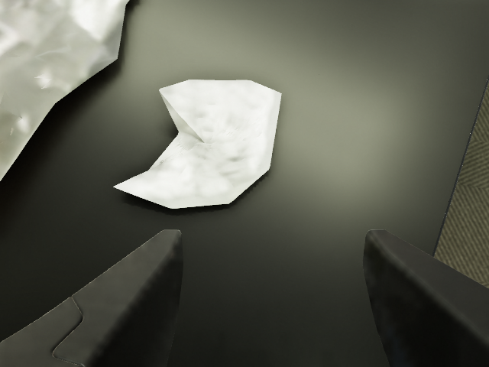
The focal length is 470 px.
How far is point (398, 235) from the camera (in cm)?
23.0
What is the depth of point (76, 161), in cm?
23.7
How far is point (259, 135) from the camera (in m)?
0.236
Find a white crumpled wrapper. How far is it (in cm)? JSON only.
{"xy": [213, 154], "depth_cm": 22.9}
